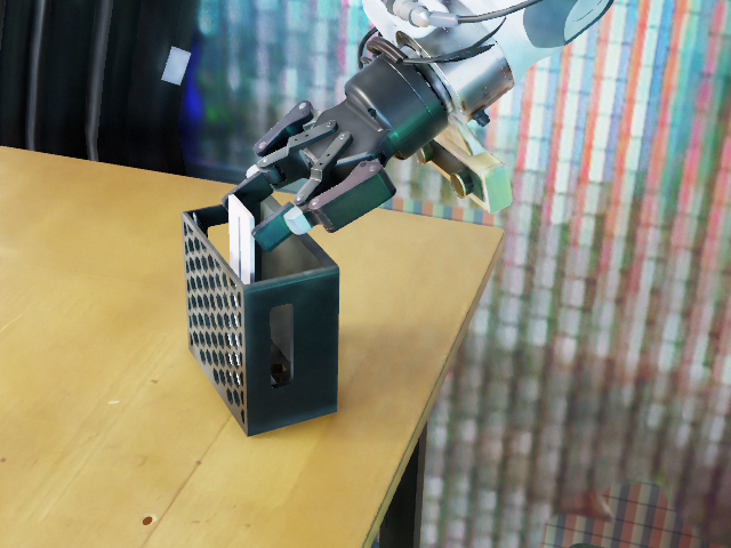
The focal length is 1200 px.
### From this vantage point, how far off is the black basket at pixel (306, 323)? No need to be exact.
91cm

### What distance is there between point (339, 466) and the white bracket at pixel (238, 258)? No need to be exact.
17cm

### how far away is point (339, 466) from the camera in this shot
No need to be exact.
91cm

